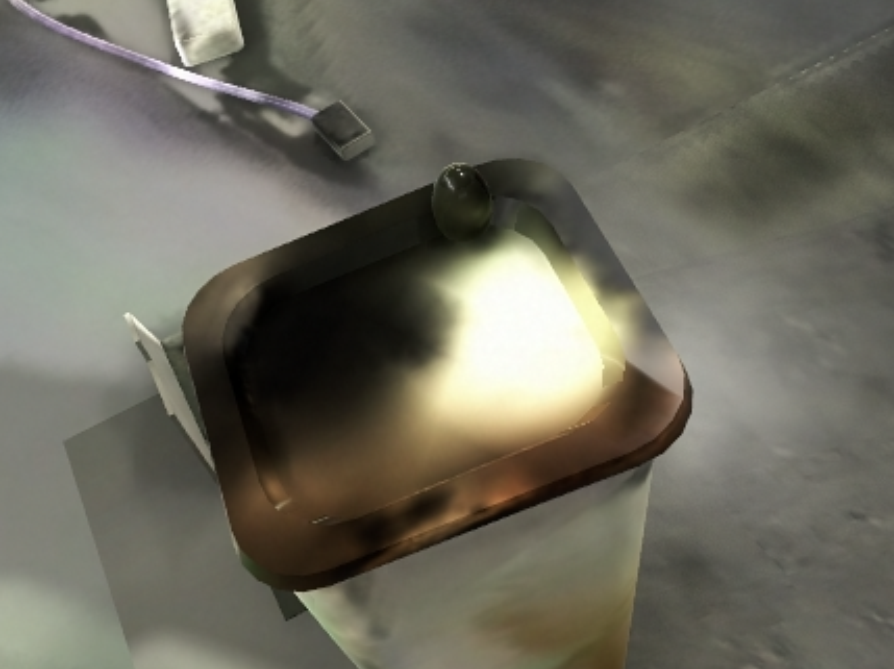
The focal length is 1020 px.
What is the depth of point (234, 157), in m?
0.770
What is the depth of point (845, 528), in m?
0.522
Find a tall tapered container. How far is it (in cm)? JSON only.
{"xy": [315, 363], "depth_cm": 30.7}
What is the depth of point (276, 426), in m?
0.300
